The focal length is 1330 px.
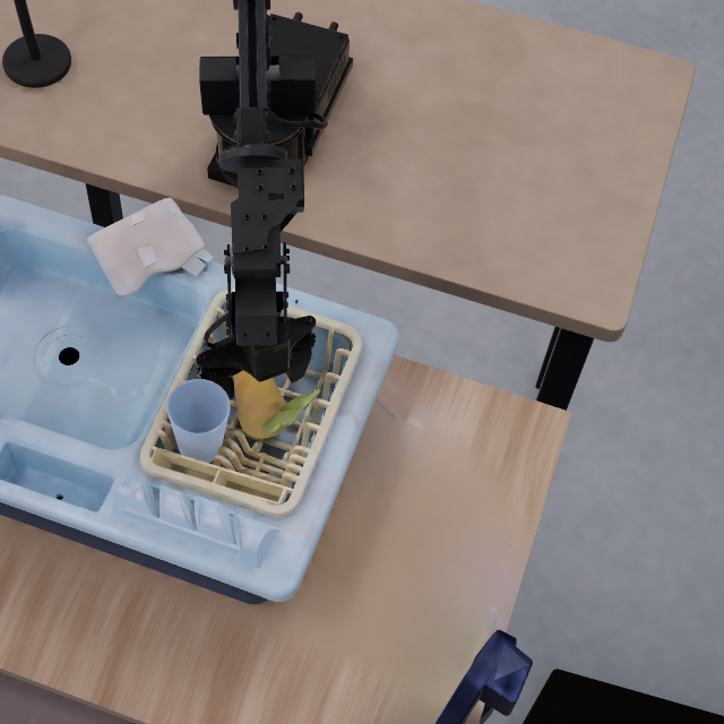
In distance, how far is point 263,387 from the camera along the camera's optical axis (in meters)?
1.11

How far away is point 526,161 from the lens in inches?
54.39

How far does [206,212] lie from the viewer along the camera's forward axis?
1.33 meters

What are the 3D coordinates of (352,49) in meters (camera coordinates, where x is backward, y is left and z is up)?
(-1.450, 0.011, 0.342)

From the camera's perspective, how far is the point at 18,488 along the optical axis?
103.5cm

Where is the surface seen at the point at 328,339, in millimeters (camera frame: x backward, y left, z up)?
(-1126, 28, 19)

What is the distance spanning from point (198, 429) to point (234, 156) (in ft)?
0.84

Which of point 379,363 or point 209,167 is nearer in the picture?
point 379,363

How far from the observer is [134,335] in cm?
117.7

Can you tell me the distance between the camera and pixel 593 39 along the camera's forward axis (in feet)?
4.85

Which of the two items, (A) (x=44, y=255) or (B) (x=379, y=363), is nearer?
(B) (x=379, y=363)

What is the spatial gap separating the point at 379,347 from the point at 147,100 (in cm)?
45.1

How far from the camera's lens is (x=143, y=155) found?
135.7cm

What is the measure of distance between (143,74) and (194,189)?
6.54 inches

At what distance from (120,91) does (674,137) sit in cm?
58.9

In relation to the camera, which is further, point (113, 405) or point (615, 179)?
point (615, 179)

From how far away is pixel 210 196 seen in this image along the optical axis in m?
1.33
